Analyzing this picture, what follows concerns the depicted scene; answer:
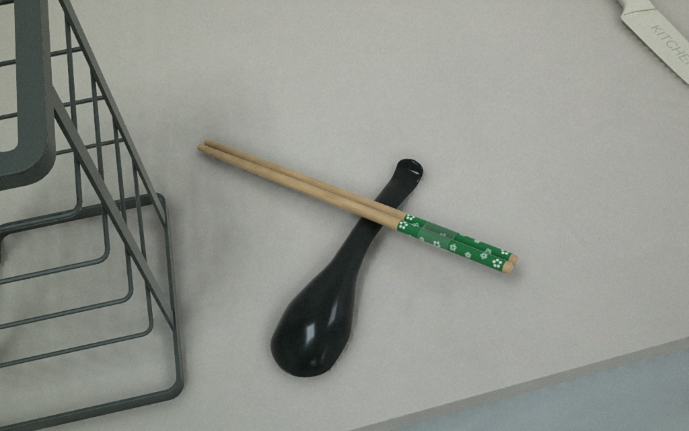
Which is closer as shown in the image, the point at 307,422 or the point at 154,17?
the point at 307,422

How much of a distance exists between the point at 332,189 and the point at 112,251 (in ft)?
0.473

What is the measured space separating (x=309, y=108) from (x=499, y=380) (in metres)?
0.235

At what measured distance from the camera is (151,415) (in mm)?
412

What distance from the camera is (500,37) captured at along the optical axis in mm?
567

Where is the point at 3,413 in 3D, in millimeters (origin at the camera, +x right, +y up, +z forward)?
(-188, -109, 419)

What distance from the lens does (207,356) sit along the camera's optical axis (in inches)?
16.94

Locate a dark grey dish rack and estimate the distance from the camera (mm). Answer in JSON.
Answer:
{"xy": [30, 55], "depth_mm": 282}

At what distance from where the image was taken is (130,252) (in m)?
0.368

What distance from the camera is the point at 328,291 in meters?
0.422

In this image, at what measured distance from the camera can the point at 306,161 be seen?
0.509 metres

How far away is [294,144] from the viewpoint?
51.9cm

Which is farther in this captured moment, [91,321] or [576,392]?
[576,392]

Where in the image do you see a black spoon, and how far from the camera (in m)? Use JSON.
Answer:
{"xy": [330, 292], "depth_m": 0.422}

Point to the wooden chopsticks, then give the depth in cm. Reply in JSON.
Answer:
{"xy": [413, 228], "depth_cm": 43.5}

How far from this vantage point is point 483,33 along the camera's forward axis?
22.47 inches

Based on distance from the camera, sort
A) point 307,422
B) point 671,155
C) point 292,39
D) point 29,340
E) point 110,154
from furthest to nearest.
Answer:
point 292,39 > point 110,154 > point 671,155 > point 29,340 > point 307,422

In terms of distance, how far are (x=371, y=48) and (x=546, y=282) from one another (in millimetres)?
230

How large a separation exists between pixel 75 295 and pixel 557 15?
39.8cm

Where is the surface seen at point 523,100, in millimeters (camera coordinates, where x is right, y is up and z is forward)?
(124, 80, 528)
